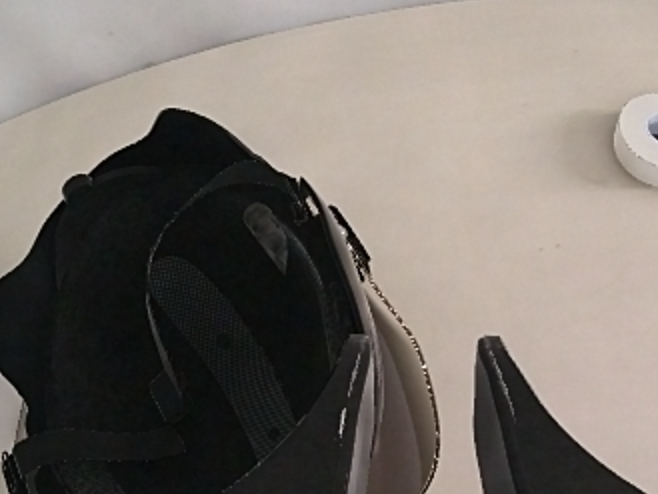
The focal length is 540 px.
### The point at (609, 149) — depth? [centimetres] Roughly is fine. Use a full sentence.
Measured from the camera, the point at (609, 149) is 37 cm away.

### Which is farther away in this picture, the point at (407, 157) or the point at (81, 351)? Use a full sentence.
Seen from the camera, of the point at (407, 157) and the point at (81, 351) the further one is the point at (407, 157).

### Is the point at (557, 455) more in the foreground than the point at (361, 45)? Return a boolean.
True

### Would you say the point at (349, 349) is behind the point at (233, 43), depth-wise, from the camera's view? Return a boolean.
False

